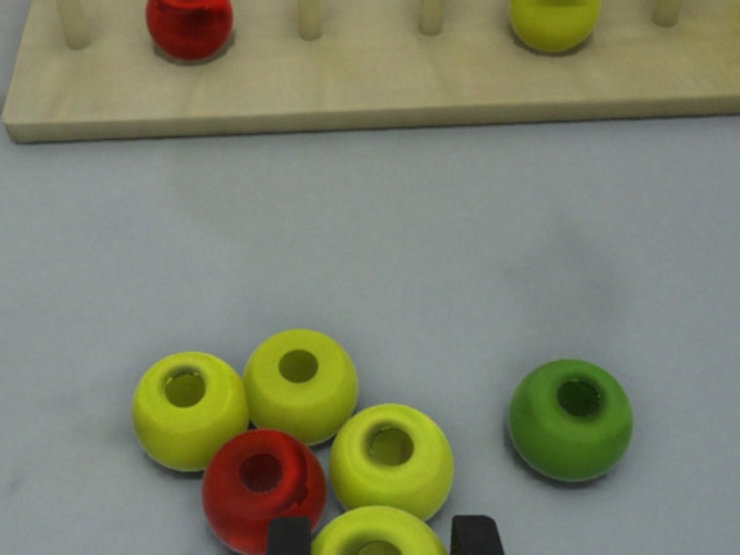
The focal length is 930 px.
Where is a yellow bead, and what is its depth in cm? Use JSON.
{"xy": [288, 369], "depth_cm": 22.7}
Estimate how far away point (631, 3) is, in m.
0.314
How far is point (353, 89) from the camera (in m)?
0.293
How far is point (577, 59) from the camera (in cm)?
29.8
